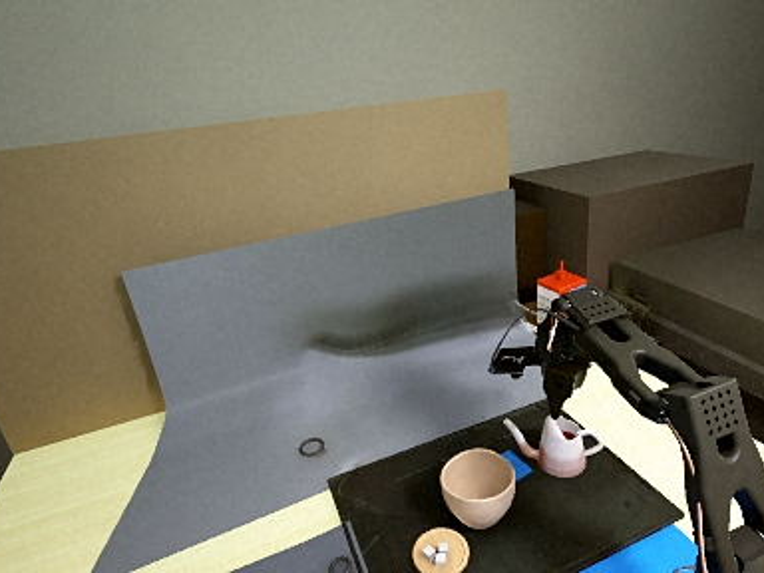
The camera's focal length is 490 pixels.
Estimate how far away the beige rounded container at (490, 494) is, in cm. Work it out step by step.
Actual size ≈ 8.7 cm
Edges: (451, 513), (505, 459)
Apparent size = √((505 − 451)² + (513 − 459)²) = 76 px
Distance = focal length × actual size / apparent size = 490 × 8.7 / 76 = 56.1 cm
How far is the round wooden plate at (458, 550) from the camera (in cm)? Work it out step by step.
Actual size ≈ 6.1 cm
Edges: (414, 550), (469, 550)
Apparent size = 469 − 414 = 55 px
Distance = focal length × actual size / apparent size = 490 × 6.1 / 55 = 54.3 cm
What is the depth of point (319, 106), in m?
1.075
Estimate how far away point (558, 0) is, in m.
1.210
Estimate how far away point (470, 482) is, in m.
0.601
